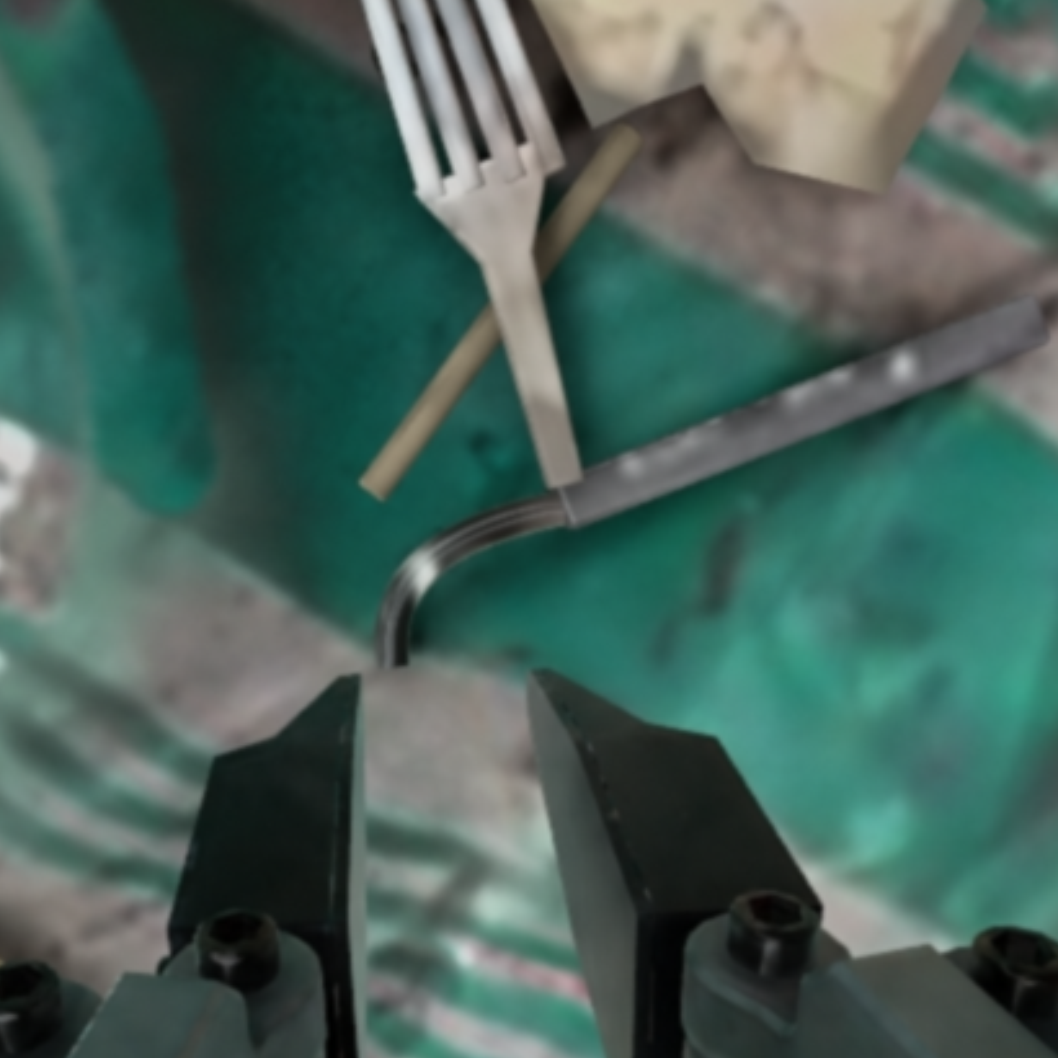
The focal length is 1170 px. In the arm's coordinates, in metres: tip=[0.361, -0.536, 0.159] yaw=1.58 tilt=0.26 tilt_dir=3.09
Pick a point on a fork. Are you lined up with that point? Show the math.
Fork: pixel (473, 194)
Spot straight below the gripper: (419, 634)
Gap right in the image ≈ 0.011 m
Gap up in the image ≈ 0.070 m
Image right, in the arm's axes = (cos(yaw), sin(yaw)) = (cos(1.58), sin(1.58)) = (-0.009, 1.000)
Image up, in the arm's axes = (-sin(yaw), cos(yaw)) = (-1.000, -0.009)
Move = gap right · image right + gap up · image up = 0.011 · (-0.009, 1.000) + 0.070 · (-1.000, -0.009) = (-0.070, 0.010) m
Goal = tip + move = (0.361, -0.536) + (-0.070, 0.010) = (0.291, -0.526) m
Distance to move = √((-0.070)² + 0.010²) = 0.071 m
Lined up (within 0.02 m)? 0.071 ≥ 0.02, so no
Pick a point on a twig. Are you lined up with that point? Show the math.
Twig: pixel (450, 378)
Spot straight below the gripper: (419, 634)
Gap right in the image ≈ 0.007 m
Gap up in the image ≈ 0.043 m
Image right, in the arm's axes = (cos(yaw), sin(yaw)) = (cos(1.58), sin(1.58)) = (-0.009, 1.000)
Image up, in the arm's axes = (-sin(yaw), cos(yaw)) = (-1.000, -0.009)
Move = gap right · image right + gap up · image up = 0.007 · (-0.009, 1.000) + 0.043 · (-1.000, -0.009) = (-0.043, 0.007) m
Goal = tip + move = (0.361, -0.536) + (-0.043, 0.007) = (0.318, -0.529) m
Distance to move = √((-0.043)² + 0.007²) = 0.044 m
Lined up (within 0.02 m)? 0.044 ≥ 0.02, so no
